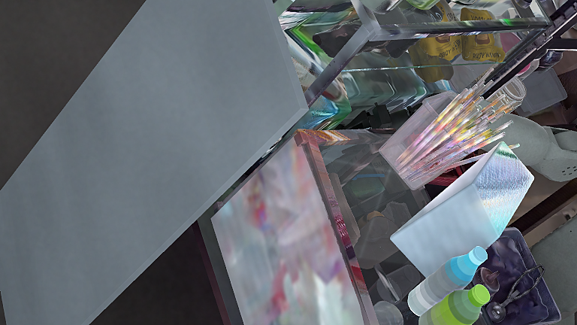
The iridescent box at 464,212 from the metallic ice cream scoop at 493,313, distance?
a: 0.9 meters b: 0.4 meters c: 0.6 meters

c: 0.6 meters

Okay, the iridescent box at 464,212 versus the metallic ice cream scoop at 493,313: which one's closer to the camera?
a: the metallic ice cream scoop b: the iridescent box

b: the iridescent box

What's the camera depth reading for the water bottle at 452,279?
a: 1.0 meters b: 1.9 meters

b: 1.9 meters

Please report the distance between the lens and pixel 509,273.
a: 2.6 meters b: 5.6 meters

a: 2.6 meters

